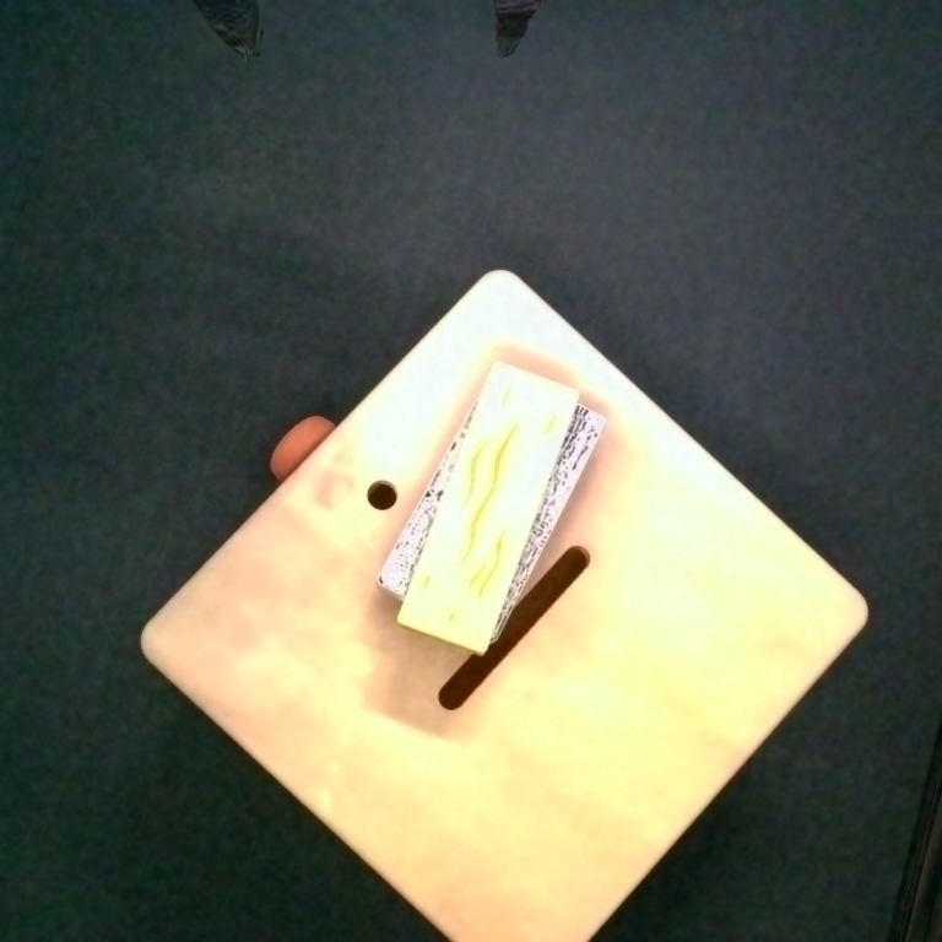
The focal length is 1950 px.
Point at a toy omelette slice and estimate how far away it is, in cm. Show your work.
Pixel: (459, 539)
Edge pixels: (439, 641), (537, 375)
Size in the image = sqrt((537 - 439)^2 + (641 - 375)^2) = 283 px
Physical size: about 7.6 cm
Distance from the camera = focal length * physical size / size in the image = 1950 * 7.6 / 283 = 52.4 cm
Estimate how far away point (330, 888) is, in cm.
64.3
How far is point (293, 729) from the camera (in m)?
0.54
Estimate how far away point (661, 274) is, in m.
0.68
